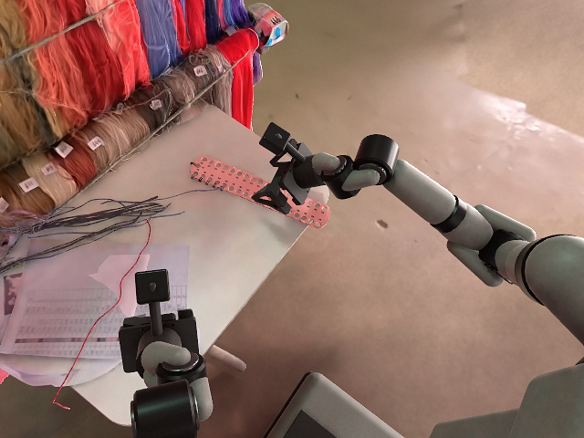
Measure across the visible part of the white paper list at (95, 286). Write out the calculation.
Actual span ≈ 20.6 cm
Edge pixels: (91, 358), (98, 241)
Span in the image = √((98 - 91)² + (358 - 241)²) = 117 px
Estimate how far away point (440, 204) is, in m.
0.703
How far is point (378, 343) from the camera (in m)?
1.737
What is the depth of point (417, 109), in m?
2.424
